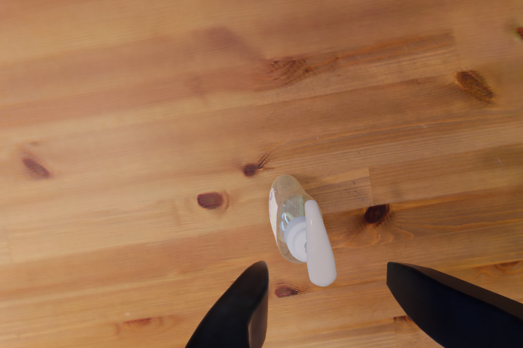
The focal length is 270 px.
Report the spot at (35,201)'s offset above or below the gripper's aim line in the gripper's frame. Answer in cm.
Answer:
In the end effector's frame, the vertical correction needed to align with the spot at (35,201) is 1.0 cm up.
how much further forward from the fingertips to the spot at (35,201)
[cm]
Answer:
About 18.7 cm along the axis.
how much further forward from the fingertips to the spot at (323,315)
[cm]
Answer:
About 18.9 cm along the axis.
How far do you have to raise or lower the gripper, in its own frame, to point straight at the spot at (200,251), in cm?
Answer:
Go 5.1 cm down.
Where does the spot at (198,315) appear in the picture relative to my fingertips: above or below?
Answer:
The spot at (198,315) appears below the fingertips in the picture.
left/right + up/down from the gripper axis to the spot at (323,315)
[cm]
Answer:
Shift 4.6 cm to the right and 12.9 cm down.
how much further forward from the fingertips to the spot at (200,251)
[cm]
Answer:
About 18.8 cm along the axis.
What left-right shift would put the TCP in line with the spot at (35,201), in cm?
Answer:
30.5 cm to the left, approximately.
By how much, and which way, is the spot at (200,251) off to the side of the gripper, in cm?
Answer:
Should be 10.4 cm to the left.
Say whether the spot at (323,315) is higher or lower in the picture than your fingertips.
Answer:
In the picture, the spot at (323,315) appears lower than the fingertips.
